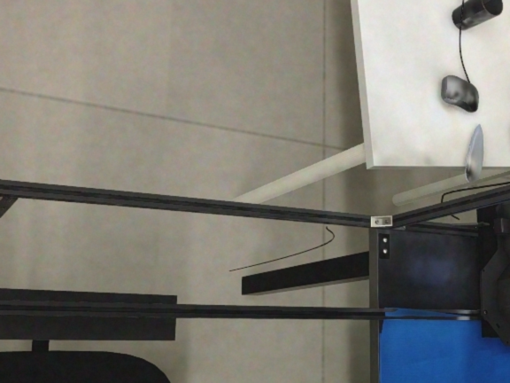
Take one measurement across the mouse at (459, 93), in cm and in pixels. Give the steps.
Physical span ≈ 5.6 cm
Edge pixels: (455, 105), (465, 80)
Apparent span = √((465 − 455)² + (105 − 80)²) = 27 px
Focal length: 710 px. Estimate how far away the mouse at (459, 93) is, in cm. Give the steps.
Depth = focal length × physical span ÷ apparent span = 710 × 5.6 ÷ 27 = 147.3 cm
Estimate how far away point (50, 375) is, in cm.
120.0
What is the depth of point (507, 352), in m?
1.426
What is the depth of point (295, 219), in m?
1.198
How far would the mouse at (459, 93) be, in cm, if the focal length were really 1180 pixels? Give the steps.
Depth = focal length × physical span ÷ apparent span = 1180 × 5.6 ÷ 27 = 244.7 cm
